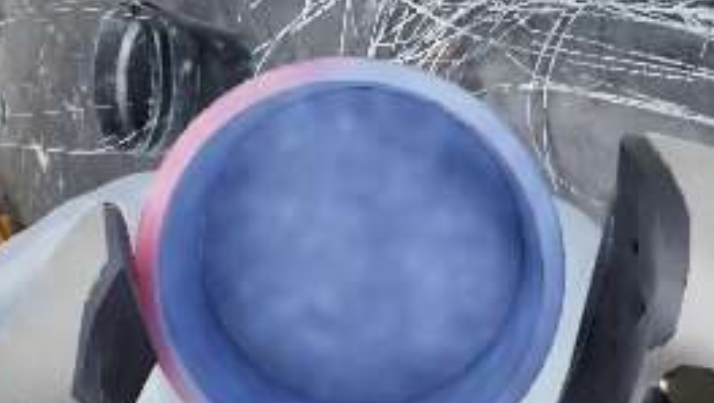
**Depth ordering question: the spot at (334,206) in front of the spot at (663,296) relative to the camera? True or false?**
False.

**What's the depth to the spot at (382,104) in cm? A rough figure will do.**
14 cm.

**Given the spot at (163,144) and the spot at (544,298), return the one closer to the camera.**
The spot at (544,298).

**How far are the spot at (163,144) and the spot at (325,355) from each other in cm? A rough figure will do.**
65 cm.

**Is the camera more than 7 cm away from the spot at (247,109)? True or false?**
True.

